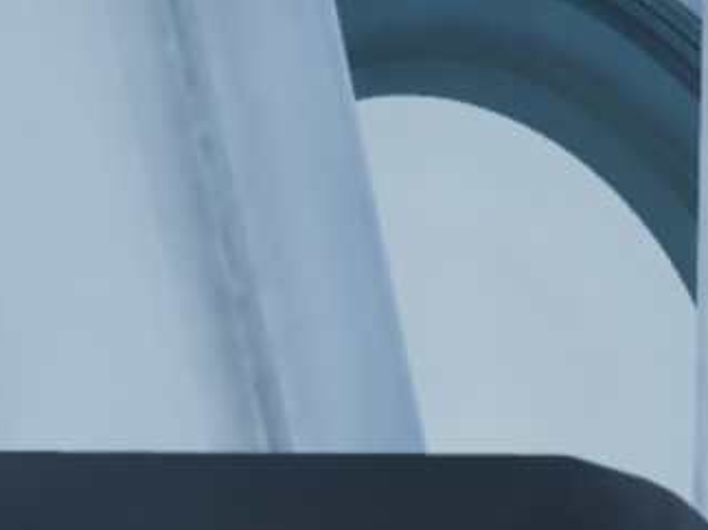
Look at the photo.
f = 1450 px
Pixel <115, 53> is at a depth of 13.1 centimeters.
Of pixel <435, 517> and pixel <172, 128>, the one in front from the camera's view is pixel <435, 517>.
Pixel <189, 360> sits 13.6 centimeters from the camera.
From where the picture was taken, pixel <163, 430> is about 14.1 centimeters away.
